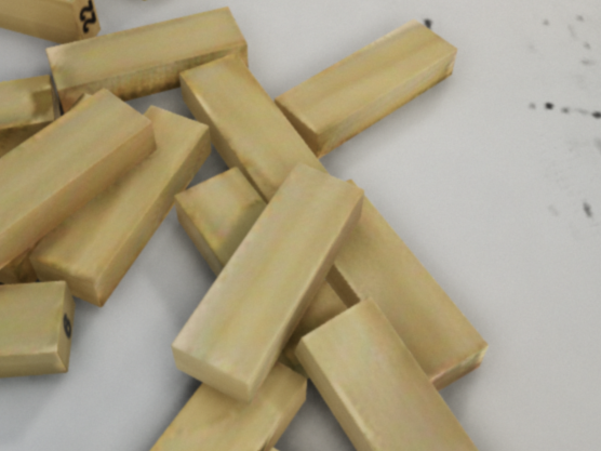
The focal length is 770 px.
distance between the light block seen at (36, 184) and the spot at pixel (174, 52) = 58 millimeters
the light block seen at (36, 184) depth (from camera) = 163 millimeters
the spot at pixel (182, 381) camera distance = 159 millimeters
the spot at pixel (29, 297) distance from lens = 159 millimeters
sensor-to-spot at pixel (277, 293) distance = 149 millimeters
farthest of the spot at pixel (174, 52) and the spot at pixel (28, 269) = The spot at pixel (174, 52)
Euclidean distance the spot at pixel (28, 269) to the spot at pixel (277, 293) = 57 millimeters
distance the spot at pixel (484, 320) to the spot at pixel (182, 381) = 66 millimeters
